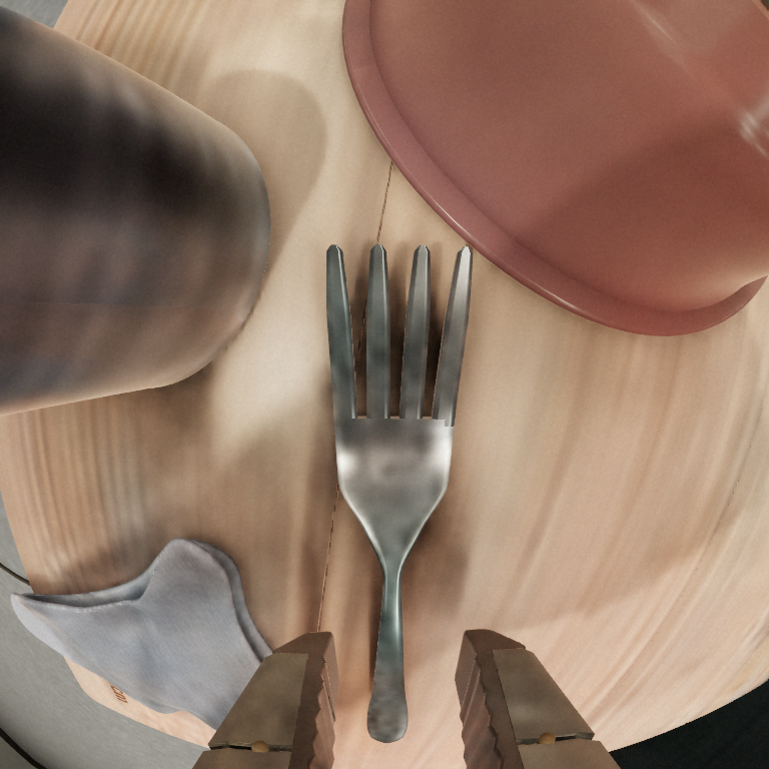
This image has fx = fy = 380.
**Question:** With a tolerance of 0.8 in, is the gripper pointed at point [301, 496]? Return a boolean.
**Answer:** False

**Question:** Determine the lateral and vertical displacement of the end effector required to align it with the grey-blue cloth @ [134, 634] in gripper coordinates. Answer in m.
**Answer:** Move 0.103 m left and 0.029 m down.

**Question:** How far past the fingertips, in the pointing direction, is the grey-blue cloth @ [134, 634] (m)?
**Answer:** Something like 0.013 m.

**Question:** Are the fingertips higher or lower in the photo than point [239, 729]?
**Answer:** In the photo, the fingertips appear higher than point [239, 729].

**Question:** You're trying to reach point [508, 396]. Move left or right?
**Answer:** Right, I think.

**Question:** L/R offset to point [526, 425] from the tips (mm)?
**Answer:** Roughly 33 mm right for point [526, 425].

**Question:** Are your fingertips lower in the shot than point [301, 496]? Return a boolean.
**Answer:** True.

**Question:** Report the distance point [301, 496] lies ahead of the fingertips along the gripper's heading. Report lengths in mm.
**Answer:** Approx. 19 mm.

